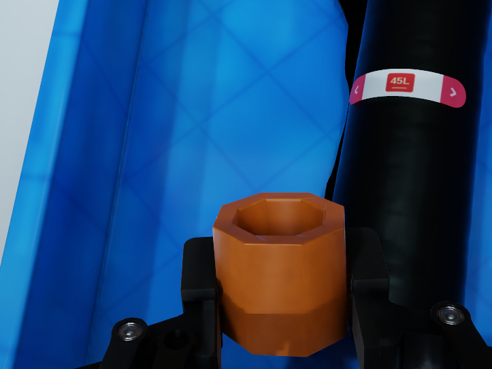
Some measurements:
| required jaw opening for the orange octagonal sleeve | 2.8 cm. |
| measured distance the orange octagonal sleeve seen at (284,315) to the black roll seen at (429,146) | 10.0 cm. |
